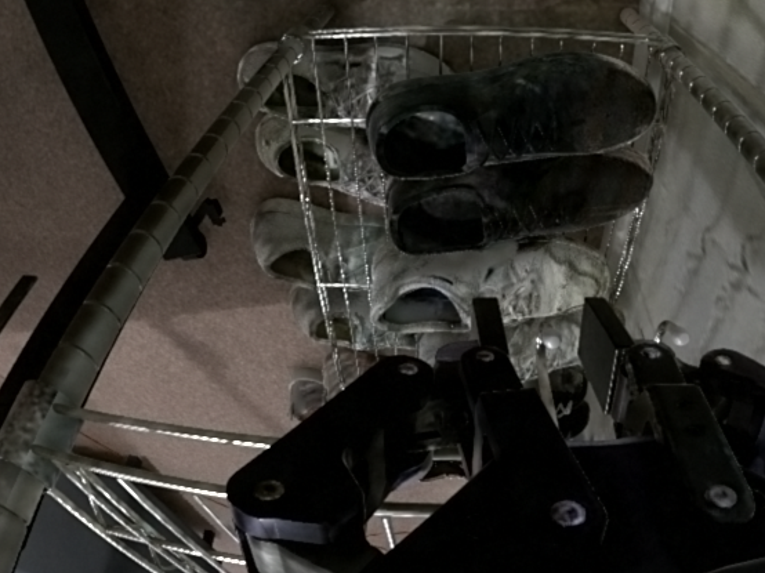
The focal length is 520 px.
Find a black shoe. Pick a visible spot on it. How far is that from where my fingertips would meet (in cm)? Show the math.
Where the fingertips would meet: pixel (537, 329), depth: about 16.9 cm
Black shoe: pixel (449, 127), depth: about 50.0 cm
Ahead = object depth - fingertip depth = 50.0 - 16.9 = 33.1 cm
Right of the fingertips: about -1.6 cm
Down from the fingertips: about -13.5 cm
Straight-line distance = sqrt(ahead^2 + right^2 + down^2) = sqrt(33.1^2 + (-1.6)^2 + (-13.5)^2) = 35.8 cm
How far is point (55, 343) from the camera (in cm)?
46.1
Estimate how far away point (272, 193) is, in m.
0.78
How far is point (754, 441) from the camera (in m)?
0.10
